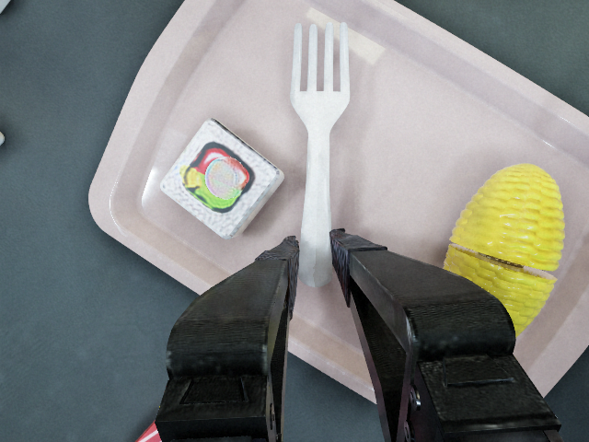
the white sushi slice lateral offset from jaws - left 0.034 meters
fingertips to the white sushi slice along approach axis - 0.015 meters
